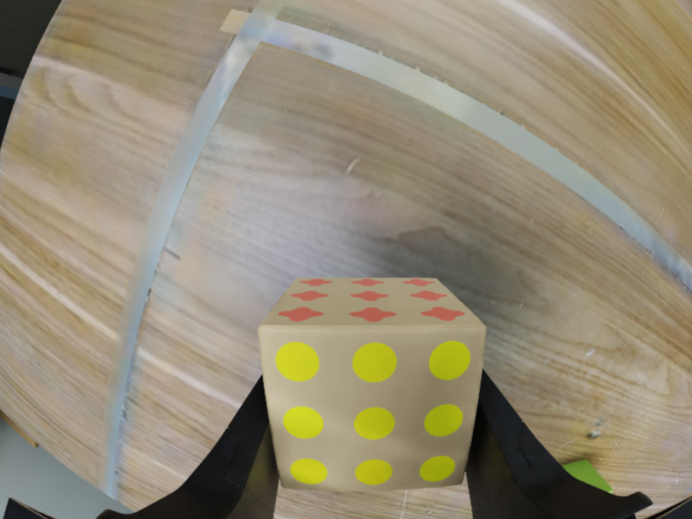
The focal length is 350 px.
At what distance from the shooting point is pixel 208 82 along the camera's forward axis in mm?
191

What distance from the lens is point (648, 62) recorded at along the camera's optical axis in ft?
0.578

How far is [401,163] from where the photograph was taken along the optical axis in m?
0.197

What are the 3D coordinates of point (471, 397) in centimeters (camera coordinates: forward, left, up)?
(8.2, -3.3, -3.7)

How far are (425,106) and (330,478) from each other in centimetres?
19.6

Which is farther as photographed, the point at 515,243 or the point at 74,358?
the point at 74,358

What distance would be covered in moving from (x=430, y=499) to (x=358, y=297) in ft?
0.789

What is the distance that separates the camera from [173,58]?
18.7cm

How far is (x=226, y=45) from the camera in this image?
18.6 centimetres

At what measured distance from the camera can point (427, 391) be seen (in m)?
0.082

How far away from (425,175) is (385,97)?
0.053 m

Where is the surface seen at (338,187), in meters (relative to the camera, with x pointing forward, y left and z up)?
(0.200, 0.005, 0.042)

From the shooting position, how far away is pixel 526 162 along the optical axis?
19.5cm

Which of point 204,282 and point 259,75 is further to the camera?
point 204,282

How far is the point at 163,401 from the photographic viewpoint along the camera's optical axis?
8.89 inches

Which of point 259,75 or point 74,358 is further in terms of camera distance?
point 74,358

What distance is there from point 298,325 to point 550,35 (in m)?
0.255
